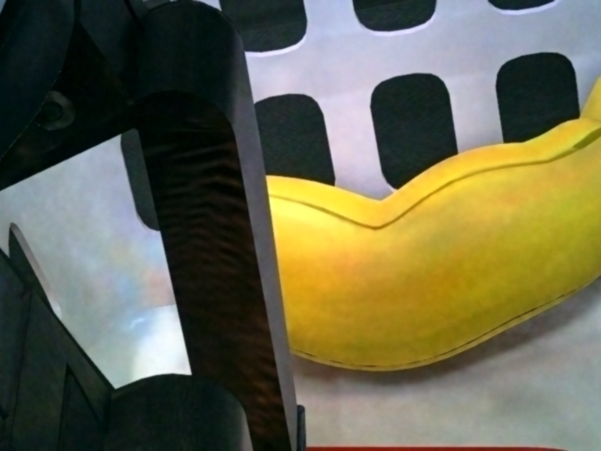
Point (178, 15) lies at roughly 21 centimeters from the camera.
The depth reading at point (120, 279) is 42 centimeters.
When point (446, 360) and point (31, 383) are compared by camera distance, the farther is point (446, 360).
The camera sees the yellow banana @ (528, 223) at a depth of 37 centimeters.
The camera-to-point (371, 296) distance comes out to 37 centimeters.
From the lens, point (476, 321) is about 38 centimeters away.
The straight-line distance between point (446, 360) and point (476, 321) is 2 centimeters.
